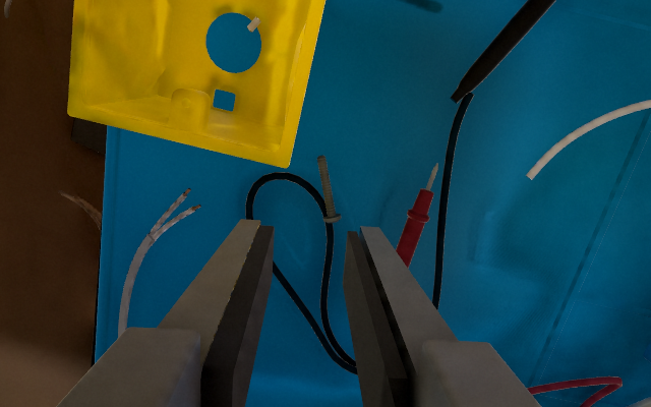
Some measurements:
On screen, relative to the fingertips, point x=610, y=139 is higher.
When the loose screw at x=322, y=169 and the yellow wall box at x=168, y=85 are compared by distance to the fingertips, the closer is the loose screw.
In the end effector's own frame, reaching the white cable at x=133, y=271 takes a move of 8.1 cm to the left, 4.5 cm down and 9.2 cm forward.
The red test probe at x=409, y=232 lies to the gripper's right.
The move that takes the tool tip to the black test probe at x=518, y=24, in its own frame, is 7.7 cm to the right, 5.8 cm up and 7.7 cm forward.
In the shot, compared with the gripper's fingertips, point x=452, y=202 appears higher.
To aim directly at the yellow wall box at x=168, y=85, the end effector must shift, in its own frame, up.
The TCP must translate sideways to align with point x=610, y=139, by 12.6 cm to the right.
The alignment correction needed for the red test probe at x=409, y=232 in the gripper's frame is 4.2 cm to the right and 2.4 cm down.
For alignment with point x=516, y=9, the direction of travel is right.
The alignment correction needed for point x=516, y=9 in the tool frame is 8.0 cm to the right and 6.5 cm up.
